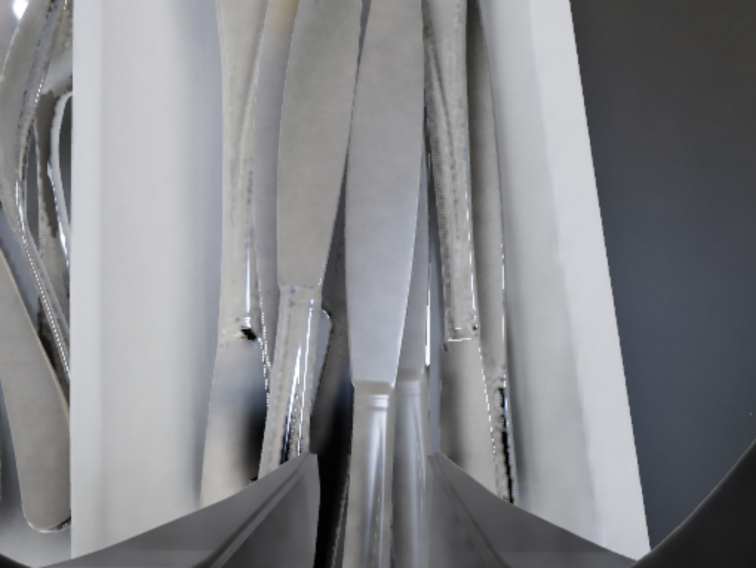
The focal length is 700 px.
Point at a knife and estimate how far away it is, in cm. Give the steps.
Pixel: (313, 76)
Edges: (277, 173), (342, 180)
Size in the image = sqrt((342 - 277)**2 + (180 - 173)**2) = 65 px
Actual size ~ 1.6 cm
Distance from the camera = focal length * actual size / size in the image = 700 * 1.6 / 65 = 17.2 cm
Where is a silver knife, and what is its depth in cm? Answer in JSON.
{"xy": [383, 230], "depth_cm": 16.4}
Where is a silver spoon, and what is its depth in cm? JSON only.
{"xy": [30, 60], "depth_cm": 14.2}
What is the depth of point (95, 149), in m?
0.138
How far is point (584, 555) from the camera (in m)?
0.063
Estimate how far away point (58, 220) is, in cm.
17.2
